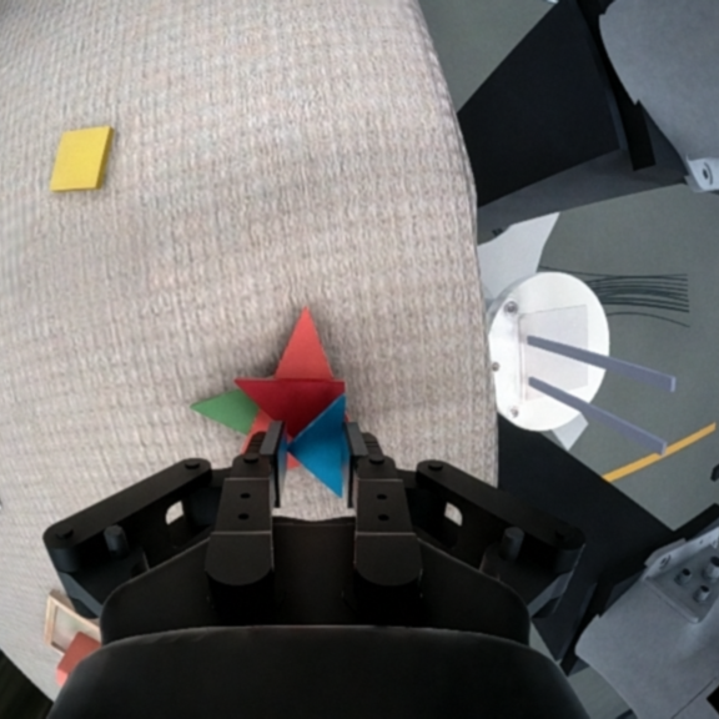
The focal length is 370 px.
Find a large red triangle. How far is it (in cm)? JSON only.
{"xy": [297, 365], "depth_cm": 16.7}
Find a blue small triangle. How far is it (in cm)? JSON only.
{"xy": [325, 454], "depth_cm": 15.7}
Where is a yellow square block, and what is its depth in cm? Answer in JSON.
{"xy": [85, 145], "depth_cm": 14.2}
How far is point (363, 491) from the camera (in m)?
0.09
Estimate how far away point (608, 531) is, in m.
0.29
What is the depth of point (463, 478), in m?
0.10
